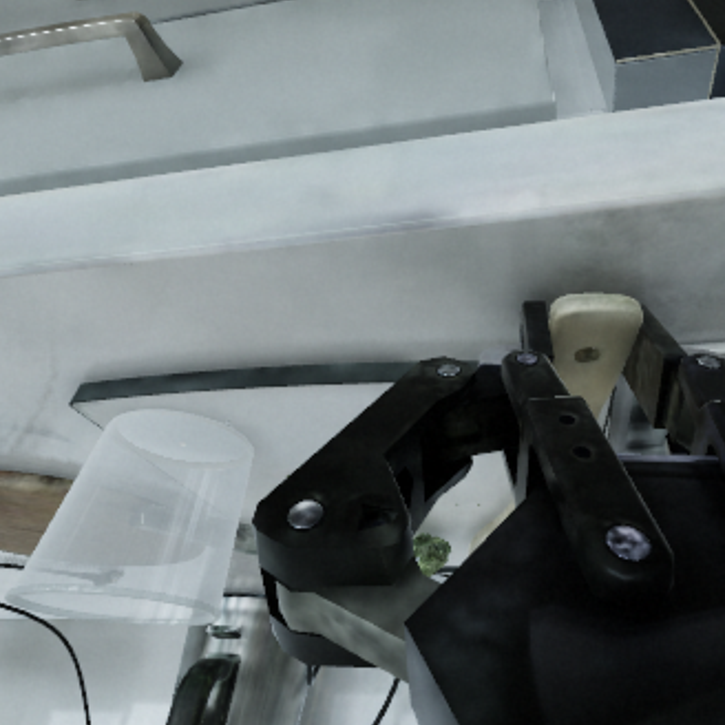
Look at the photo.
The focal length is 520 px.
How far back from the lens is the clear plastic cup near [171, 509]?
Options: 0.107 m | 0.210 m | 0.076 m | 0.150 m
0.210 m
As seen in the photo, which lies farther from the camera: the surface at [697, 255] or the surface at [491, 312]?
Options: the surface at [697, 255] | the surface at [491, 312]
the surface at [491, 312]
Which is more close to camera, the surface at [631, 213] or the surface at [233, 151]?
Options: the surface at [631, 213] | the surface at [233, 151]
the surface at [631, 213]
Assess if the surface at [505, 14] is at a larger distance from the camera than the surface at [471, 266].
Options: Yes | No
Yes
